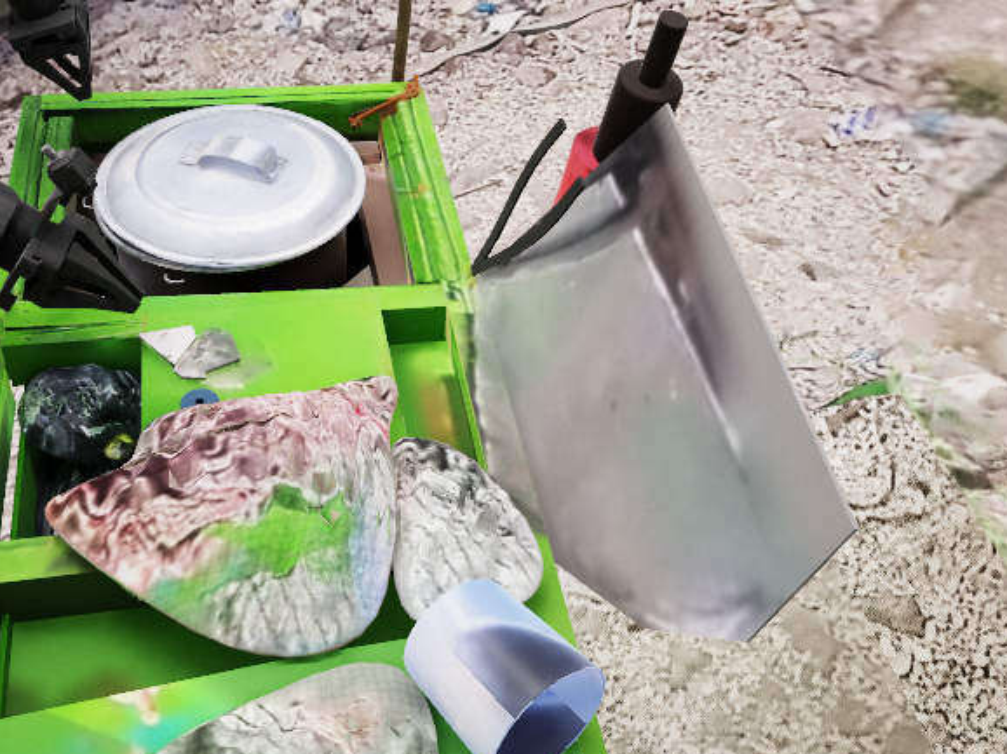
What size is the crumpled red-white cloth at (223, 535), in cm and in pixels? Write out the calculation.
Physical size ≈ 22.5 cm
Edges: (83, 558), (395, 507)
Size in pixels = √((395 − 83)² + (558 − 507)²) = 316 px
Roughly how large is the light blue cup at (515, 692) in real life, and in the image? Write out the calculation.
Physical size ≈ 13.3 cm
Edges: (430, 607), (569, 746)
Size in pixels = √((569 − 430)² + (746 − 607)²) = 197 px
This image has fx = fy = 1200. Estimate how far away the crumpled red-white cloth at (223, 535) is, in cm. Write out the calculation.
Distance from the camera = focal length × physical size / size in pixels = 1200 × 22.5 / 316 = 85.4 cm
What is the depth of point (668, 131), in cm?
93.5
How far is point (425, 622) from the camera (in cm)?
76.7
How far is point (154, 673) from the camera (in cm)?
88.2
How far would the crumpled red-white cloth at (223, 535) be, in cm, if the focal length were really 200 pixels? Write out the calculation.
Distance from the camera = focal length × physical size / size in pixels = 200 × 22.5 / 316 = 14.2 cm
